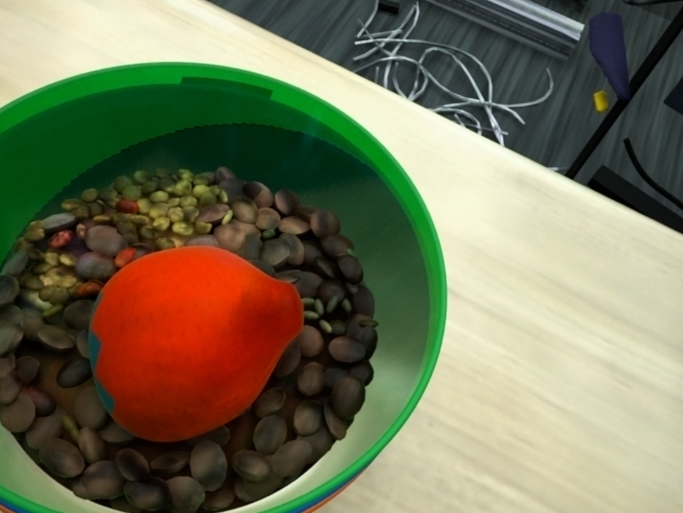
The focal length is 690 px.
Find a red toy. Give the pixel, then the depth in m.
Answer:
(220, 341), 0.142 m

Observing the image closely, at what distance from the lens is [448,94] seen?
1.747 m

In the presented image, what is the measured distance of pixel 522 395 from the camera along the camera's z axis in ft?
0.730

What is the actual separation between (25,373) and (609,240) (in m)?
0.207

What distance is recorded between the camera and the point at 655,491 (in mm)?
213

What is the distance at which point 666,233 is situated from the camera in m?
0.271

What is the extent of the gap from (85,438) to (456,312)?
0.418 ft

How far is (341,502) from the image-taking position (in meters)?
0.195

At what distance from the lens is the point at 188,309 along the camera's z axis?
0.141 metres

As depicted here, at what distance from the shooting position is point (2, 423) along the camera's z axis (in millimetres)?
155

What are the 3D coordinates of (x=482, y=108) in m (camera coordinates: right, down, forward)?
(0.359, -0.376, 1.740)

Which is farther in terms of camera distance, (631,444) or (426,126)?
(426,126)

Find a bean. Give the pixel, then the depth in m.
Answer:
(40, 397), 0.158 m

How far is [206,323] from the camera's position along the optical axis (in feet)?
0.464

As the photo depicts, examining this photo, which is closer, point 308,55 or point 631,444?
point 631,444

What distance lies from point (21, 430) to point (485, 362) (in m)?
0.139

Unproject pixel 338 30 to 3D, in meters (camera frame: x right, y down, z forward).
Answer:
(-0.007, -0.596, 1.805)

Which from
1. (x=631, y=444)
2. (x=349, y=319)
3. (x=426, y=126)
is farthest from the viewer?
(x=426, y=126)

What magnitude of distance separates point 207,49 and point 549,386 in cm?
18.5
